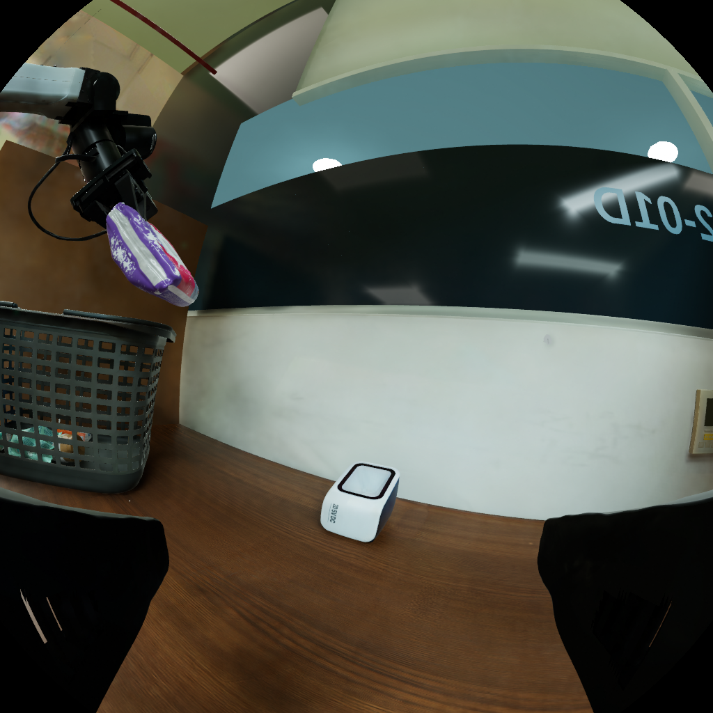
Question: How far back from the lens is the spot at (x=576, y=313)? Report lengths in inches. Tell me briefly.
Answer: Looking through the camera, the spot at (x=576, y=313) is about 18.4in away.

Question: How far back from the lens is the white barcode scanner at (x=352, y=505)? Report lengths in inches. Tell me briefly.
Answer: Looking through the camera, the white barcode scanner at (x=352, y=505) is about 15.6in away.

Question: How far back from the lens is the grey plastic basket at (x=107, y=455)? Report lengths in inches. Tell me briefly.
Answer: Looking through the camera, the grey plastic basket at (x=107, y=455) is about 16.8in away.

